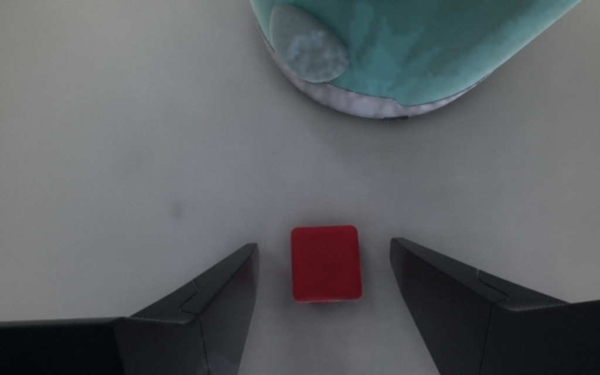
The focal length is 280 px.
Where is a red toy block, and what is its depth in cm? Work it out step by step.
Position in the image: (312, 270)
Edge pixels: (324, 226), (327, 301)
Size in pixels = √((327 − 324)² + (301 − 226)²) = 75 px
Physical size ≈ 2.6 cm
Distance from the camera = focal length × physical size / size in pixels = 280 × 2.6 / 75 = 9.7 cm
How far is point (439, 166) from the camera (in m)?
0.135
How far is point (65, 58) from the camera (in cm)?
14.9
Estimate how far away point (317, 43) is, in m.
0.086
